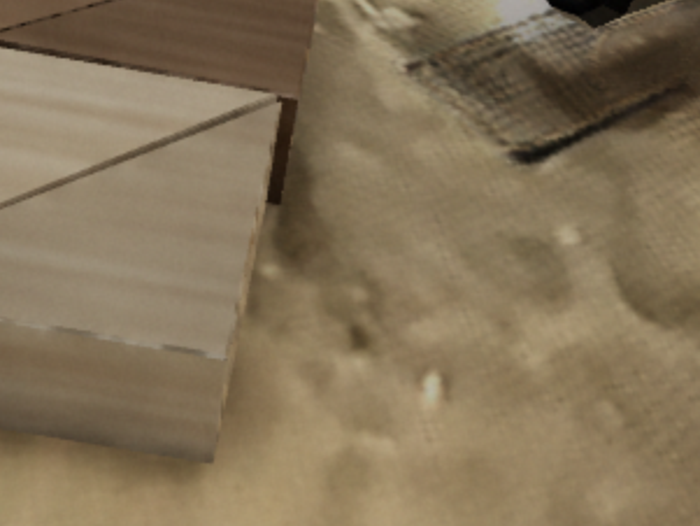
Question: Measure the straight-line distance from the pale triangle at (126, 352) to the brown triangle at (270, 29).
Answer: 2.7 inches

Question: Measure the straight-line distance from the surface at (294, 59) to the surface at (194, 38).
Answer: 0.7 inches

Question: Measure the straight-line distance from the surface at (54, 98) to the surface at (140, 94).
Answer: 0.5 inches

